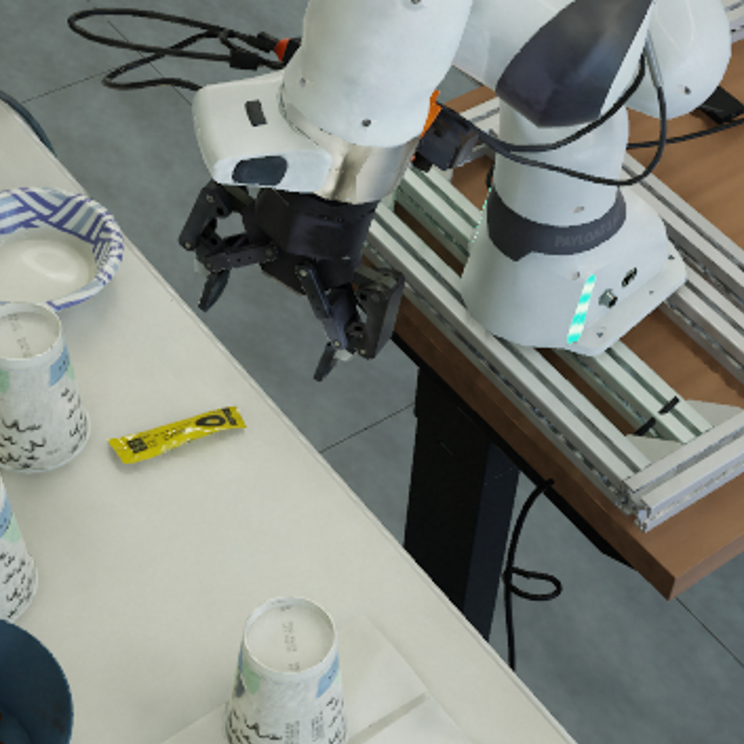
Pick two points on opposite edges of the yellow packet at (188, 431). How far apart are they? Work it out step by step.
Physical size ≈ 10.6 cm
Opposite edges: (115, 452), (241, 417)
Size in the image = √((241 - 115)² + (452 - 417)²) = 131 px
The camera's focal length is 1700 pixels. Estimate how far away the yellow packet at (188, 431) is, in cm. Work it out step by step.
Depth = focal length · physical size / size in the image = 1700 · 10.6 / 131 = 137.6 cm
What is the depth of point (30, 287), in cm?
143.9
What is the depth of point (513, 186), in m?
1.467
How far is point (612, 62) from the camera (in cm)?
98.1
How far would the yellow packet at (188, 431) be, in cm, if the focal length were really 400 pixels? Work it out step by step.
Depth = focal length · physical size / size in the image = 400 · 10.6 / 131 = 32.4 cm
